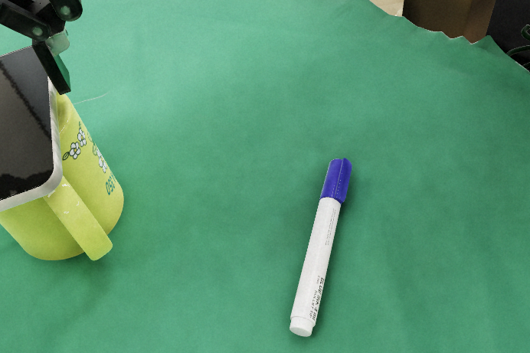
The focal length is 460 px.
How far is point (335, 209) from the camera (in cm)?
30.9
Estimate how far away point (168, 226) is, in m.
0.337
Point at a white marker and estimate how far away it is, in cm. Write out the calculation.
Pixel: (313, 269)
Edge pixels: (303, 264), (326, 269)
Size in pixels = sqrt((326 - 303)^2 + (269 - 264)^2) = 24 px
Physical size ≈ 1.4 cm
Depth = focal length * physical size / size in pixels = 460 * 1.4 / 24 = 26.8 cm
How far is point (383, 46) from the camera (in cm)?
43.7
